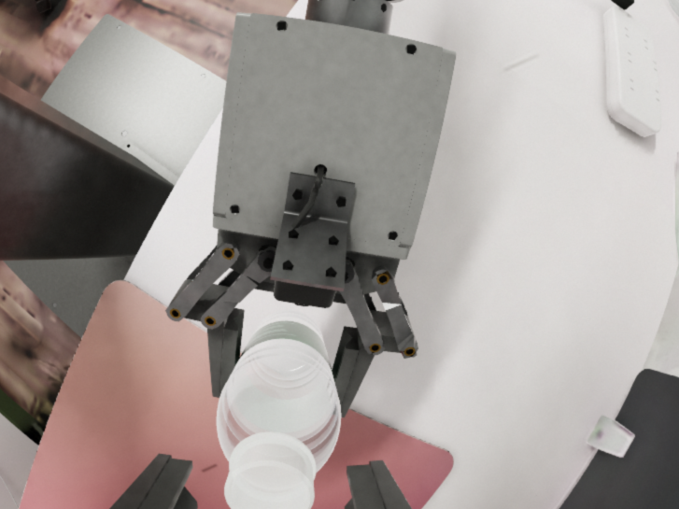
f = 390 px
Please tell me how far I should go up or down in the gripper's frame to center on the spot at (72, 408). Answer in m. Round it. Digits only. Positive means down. 0.09
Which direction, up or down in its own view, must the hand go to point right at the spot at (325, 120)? up
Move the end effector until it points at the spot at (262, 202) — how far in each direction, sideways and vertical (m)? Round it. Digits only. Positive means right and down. [-0.01, -0.10]
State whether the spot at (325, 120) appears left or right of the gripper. right
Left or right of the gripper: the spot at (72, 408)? left
